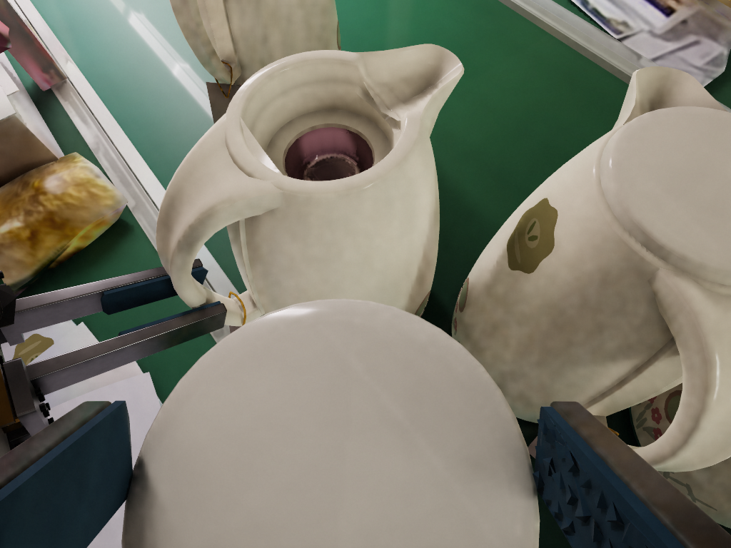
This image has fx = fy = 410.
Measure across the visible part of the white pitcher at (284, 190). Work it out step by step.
True size ≈ 12.9 cm
Endpoints: (162, 198), (437, 182)
Size in the image = √((437 - 162)² + (198 - 182)²) = 275 px
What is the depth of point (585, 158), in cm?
18.5
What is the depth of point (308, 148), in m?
0.234
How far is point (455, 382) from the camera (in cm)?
9.4
